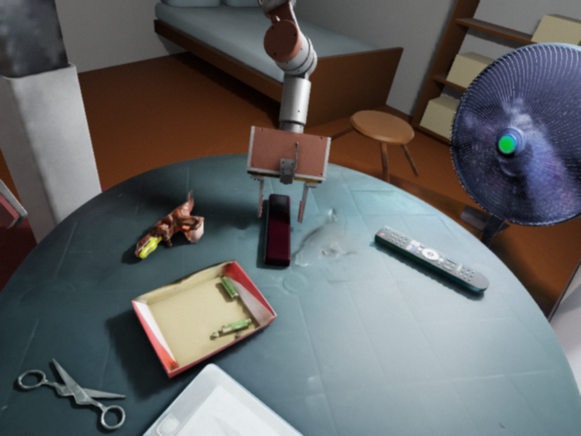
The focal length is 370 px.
<question>Which is farther from the spot the photo was taken from, the silver scissors at x=65, y=390 or the remote control at x=476, y=284?</question>
<answer>the remote control</answer>
<question>Which one is more distant from the lens: the brown toy dinosaur at x=163, y=228 or point x=487, y=376?</question>
<answer>the brown toy dinosaur at x=163, y=228</answer>
<question>Tell me how far into the scene the long dark maroon bar at x=279, y=258 sits, measured from the camera.</question>
<answer>approximately 64.5 centimetres</answer>
<question>Tell me the distance from the viewpoint to point x=125, y=359.</question>
<answer>approximately 48.3 centimetres</answer>
<question>What's farther from the viewpoint: the round stool at x=383, y=128 or point x=65, y=359?</question>
<answer>the round stool at x=383, y=128</answer>
